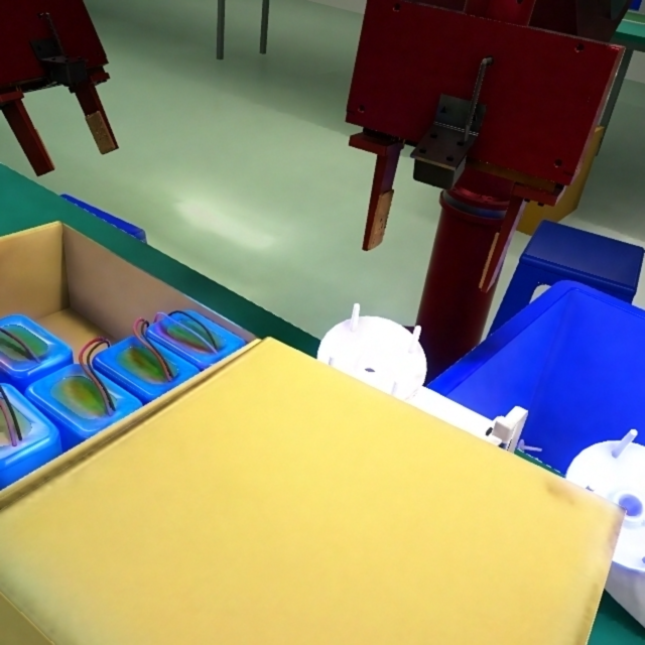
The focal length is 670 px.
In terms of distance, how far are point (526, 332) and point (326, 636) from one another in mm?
678

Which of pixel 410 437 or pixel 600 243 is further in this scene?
pixel 600 243

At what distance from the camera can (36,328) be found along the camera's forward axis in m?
0.39

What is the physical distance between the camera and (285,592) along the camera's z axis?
0.26 meters

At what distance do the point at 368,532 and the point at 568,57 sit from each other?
26.2 centimetres

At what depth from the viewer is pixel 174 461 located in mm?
306

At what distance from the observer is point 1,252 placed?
1.531 ft

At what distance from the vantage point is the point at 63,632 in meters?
0.23

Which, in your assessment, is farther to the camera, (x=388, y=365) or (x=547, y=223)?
(x=547, y=223)

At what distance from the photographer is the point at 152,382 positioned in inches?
14.24

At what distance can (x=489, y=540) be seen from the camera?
0.29 metres

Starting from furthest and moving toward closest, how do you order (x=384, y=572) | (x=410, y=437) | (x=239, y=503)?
(x=410, y=437), (x=239, y=503), (x=384, y=572)

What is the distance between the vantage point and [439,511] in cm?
29.9

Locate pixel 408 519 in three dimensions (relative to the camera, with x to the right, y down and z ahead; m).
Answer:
(0.037, 0.086, 0.293)

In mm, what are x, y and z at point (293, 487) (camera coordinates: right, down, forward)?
(-13, 74, 301)

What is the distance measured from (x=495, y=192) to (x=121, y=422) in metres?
0.91

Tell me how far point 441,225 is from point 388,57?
2.630 ft

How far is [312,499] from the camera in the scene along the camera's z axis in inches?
11.67

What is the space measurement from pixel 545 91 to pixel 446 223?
31.68 inches

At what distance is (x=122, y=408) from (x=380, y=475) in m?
0.13

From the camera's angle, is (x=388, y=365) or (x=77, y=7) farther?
(x=77, y=7)

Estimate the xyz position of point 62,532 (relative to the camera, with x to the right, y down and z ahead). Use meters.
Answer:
(-0.103, 0.083, 0.267)

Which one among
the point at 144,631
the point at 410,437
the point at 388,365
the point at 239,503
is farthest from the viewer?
the point at 388,365
